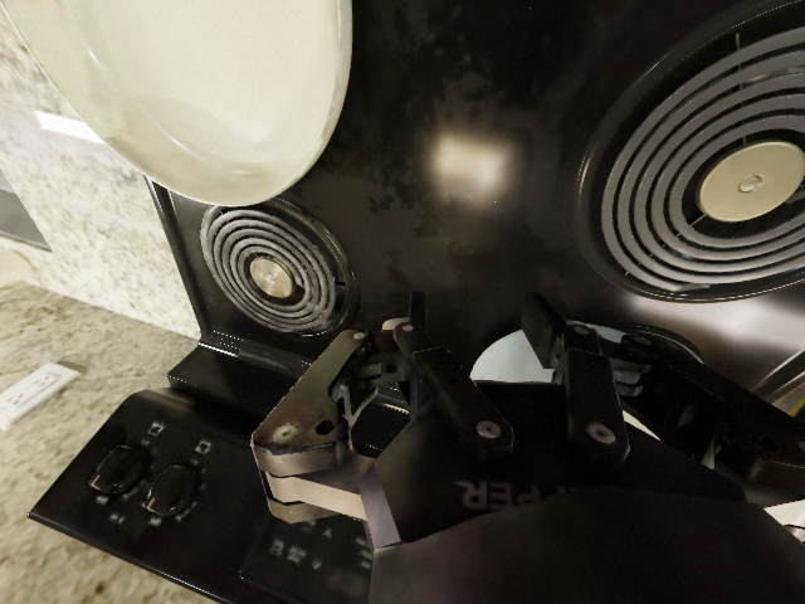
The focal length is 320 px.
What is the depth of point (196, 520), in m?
0.365
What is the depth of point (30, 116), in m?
0.460
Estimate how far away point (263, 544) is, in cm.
35.6
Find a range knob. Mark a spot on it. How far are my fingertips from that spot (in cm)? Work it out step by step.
Where the fingertips would meet: at (472, 306), depth ~ 17.1 cm
Range knob: at (123, 468), depth ~ 37.9 cm
Forward = object depth - fingertip depth = 37.9 - 17.1 = 20.8 cm
Right of the fingertips ~ -37.3 cm
Down from the fingertips ~ 19.8 cm
Total distance = sqrt(forward**2 + right**2 + down**2) = sqrt(20.8**2 + (-37.3)**2 + 19.8**2) = 47.1 cm
